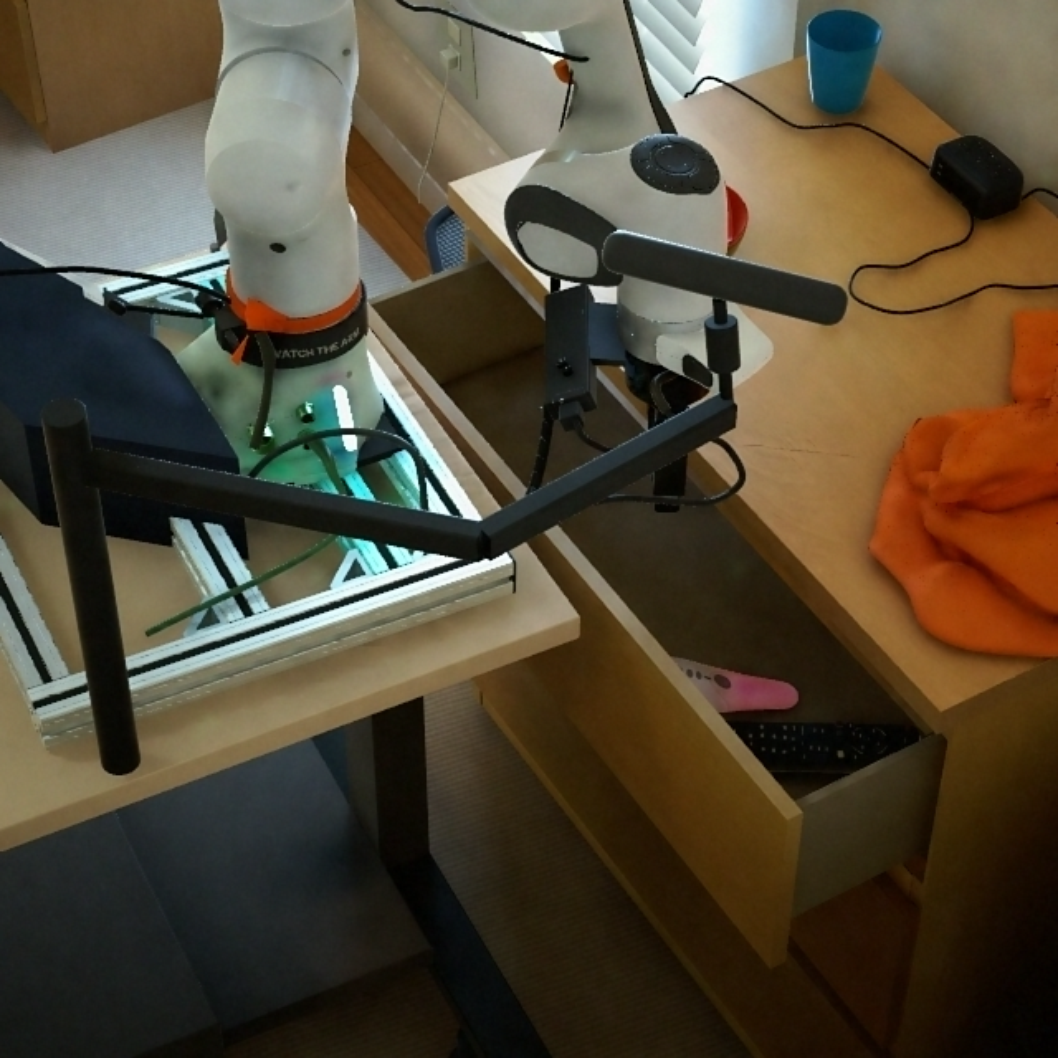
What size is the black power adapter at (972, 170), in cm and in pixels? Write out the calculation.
True size ≈ 9.9 cm
Edge pixels: (942, 142), (1014, 208)
Size in pixels = √((1014 − 942)² + (208 − 142)²) = 98 px
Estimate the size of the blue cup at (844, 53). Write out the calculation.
True size ≈ 10.6 cm
Edge pixels: (844, 9), (844, 114)
Size in pixels = 114 − 9 = 105 px
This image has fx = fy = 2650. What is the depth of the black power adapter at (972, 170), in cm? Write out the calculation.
Depth = focal length × true size / size in pixels = 2650 × 9.9 / 98 = 267.7 cm
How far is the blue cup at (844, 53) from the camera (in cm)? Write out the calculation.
Depth = focal length × true size / size in pixels = 2650 × 10.6 / 105 = 267.5 cm
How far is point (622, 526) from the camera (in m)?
2.61
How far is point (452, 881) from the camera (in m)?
3.00
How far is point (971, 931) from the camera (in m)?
2.42
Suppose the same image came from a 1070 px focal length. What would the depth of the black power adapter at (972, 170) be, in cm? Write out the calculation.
Depth = focal length × true size / size in pixels = 1070 × 9.9 / 98 = 108.1 cm
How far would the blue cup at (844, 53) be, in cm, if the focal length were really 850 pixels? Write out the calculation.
Depth = focal length × true size / size in pixels = 850 × 10.6 / 105 = 85.8 cm
